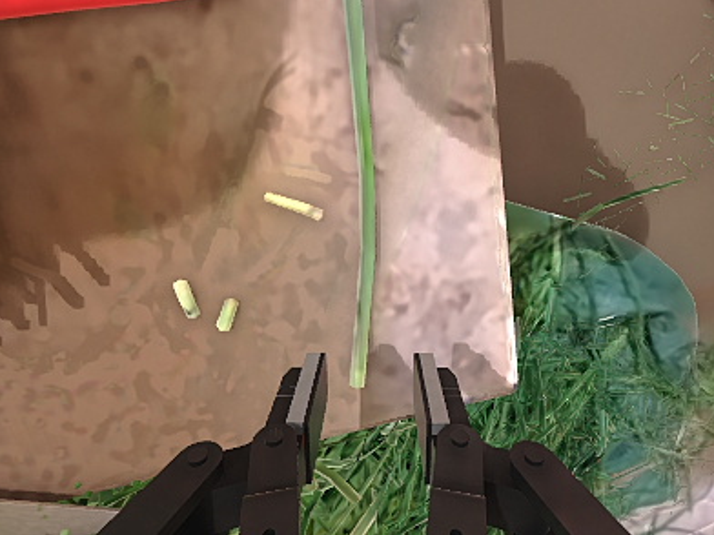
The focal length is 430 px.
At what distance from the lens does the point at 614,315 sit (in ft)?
1.907

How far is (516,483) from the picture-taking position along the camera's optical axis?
0.117 m

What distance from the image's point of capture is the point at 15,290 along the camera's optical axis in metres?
0.215

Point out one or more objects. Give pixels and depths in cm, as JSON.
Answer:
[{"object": "red tie strip", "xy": [19, 6], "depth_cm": 16.5}]

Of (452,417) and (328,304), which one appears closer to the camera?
(452,417)

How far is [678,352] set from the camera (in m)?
0.633

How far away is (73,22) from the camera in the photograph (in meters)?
0.171

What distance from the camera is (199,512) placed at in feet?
0.400

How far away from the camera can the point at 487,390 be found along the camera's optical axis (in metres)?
0.264

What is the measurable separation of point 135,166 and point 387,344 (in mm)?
153

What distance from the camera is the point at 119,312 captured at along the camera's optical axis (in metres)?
0.224

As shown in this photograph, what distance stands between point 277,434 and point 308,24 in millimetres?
159

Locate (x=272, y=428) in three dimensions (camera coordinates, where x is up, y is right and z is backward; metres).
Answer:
(-0.043, -0.023, -0.131)

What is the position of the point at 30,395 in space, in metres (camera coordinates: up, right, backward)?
(-0.060, -0.160, -0.237)

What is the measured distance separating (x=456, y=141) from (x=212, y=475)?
16.5 cm

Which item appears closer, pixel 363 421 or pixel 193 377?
pixel 193 377

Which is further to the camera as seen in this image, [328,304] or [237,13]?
[328,304]

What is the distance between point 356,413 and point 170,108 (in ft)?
0.614
